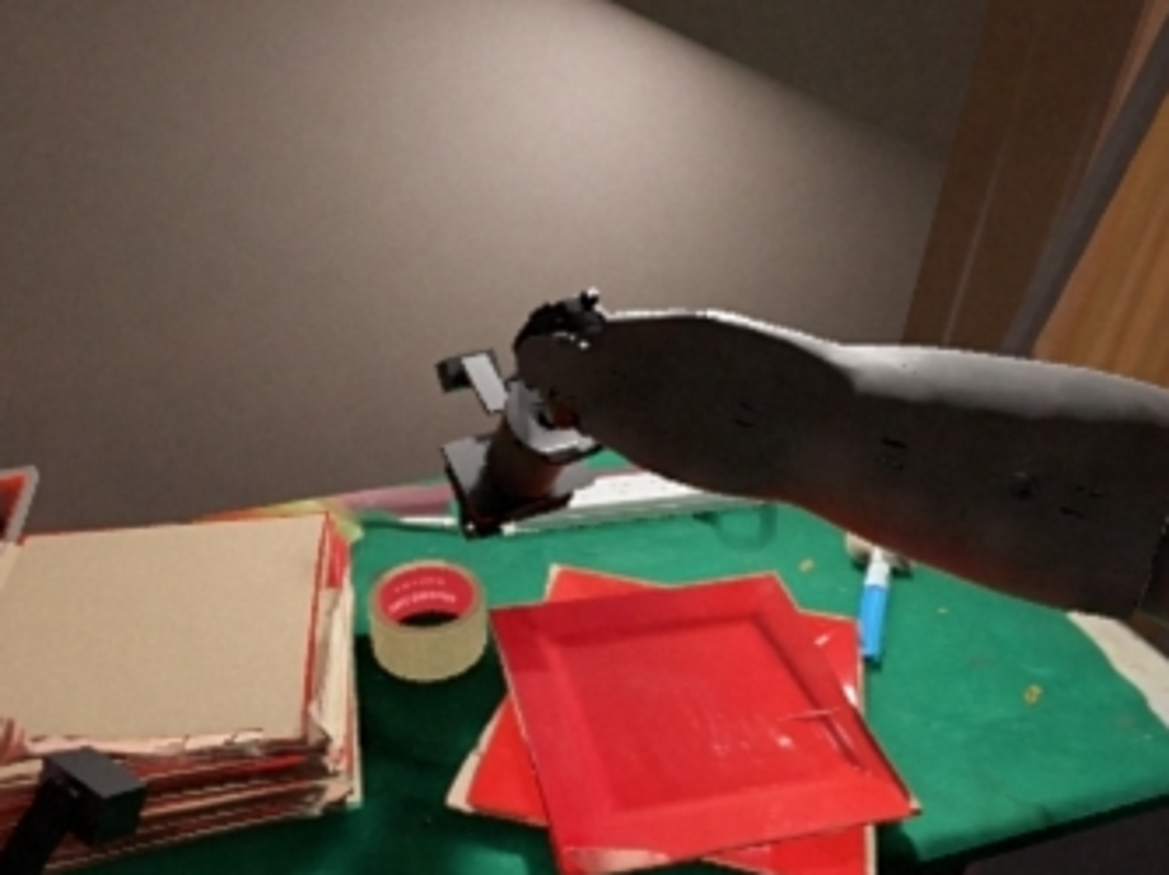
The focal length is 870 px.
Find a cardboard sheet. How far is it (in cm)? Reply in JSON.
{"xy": [61, 624], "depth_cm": 61.2}
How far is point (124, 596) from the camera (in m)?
0.64
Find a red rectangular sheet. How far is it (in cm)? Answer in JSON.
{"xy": [484, 789], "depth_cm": 57.7}
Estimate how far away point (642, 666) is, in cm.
67.2
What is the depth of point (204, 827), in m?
0.55
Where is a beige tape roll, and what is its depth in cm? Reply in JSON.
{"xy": [446, 656], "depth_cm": 67.3}
